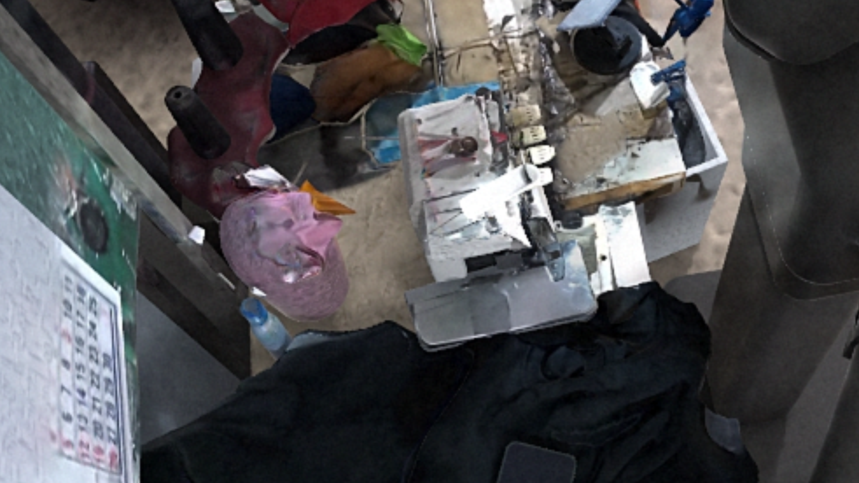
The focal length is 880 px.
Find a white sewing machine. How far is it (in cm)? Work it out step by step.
Position in the image: (497, 209)
Opposite edges: (427, 105), (475, 270)
Size in the image = √((475 - 427)² + (270 - 105)²) = 172 px
True size ≈ 19.6 cm
Depth = focal length · true size / size in the image = 880 · 19.6 / 172 = 100.3 cm
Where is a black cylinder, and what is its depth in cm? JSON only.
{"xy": [193, 16], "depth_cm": 100.1}
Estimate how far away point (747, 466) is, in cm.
106.5
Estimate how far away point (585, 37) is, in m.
1.252
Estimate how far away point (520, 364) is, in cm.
101.4
